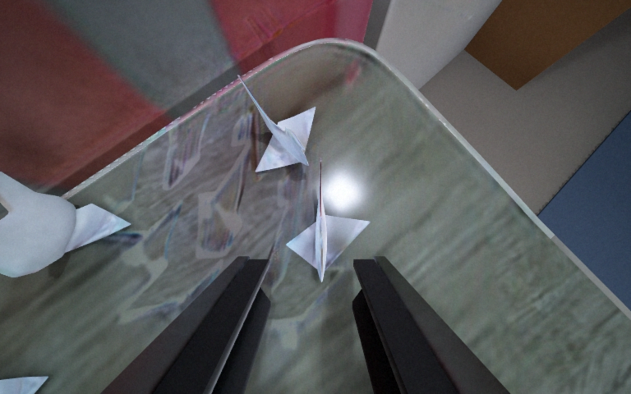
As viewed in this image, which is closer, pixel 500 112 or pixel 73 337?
pixel 73 337

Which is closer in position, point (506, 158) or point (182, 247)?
point (182, 247)

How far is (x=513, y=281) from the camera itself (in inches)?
4.60

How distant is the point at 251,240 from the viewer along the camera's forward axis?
0.401 ft

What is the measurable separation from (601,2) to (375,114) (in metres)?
1.14

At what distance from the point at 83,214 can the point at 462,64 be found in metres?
1.39

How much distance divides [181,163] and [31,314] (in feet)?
0.38

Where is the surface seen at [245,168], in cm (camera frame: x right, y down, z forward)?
(-4.5, -1.8, 13.1)

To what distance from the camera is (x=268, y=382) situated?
4.26 inches

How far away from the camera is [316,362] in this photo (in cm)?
11.0

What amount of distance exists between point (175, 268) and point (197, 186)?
49mm

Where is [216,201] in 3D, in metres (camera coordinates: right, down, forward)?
(-0.061, 0.003, 0.127)

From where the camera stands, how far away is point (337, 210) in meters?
0.12

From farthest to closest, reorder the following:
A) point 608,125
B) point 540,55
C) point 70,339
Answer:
1. point 608,125
2. point 540,55
3. point 70,339

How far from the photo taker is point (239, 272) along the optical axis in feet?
0.22

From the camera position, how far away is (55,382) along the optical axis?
10.9 cm

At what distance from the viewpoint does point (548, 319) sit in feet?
0.37
